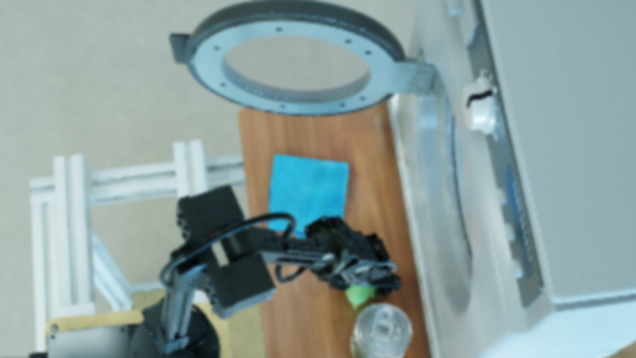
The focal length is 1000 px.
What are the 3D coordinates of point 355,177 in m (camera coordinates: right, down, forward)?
(0.049, -0.002, 1.309)

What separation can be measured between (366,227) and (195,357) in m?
0.325

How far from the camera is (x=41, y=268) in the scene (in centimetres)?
128.0

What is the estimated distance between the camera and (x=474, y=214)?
0.917m

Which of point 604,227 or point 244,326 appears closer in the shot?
point 604,227

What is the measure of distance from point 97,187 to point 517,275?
672mm

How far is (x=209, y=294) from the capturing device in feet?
2.755

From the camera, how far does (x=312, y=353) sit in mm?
1228

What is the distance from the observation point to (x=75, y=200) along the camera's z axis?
1253 millimetres

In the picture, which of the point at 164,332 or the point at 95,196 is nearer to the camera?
the point at 164,332

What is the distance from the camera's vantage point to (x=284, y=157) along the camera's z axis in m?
1.310

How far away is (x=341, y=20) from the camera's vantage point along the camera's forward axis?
101.1 centimetres

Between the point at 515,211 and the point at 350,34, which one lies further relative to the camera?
the point at 350,34

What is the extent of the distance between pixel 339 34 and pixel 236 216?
0.275m

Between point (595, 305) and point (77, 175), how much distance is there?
0.725 metres

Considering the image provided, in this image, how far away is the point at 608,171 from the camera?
795 mm

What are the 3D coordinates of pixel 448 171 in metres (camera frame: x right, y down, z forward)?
(0.154, -0.008, 1.190)
